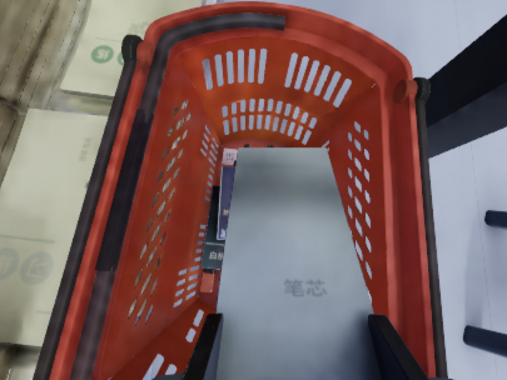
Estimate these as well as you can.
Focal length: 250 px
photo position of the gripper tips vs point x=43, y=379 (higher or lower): Higher.
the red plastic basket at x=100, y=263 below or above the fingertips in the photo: Above.
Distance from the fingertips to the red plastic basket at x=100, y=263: 7.7 in.
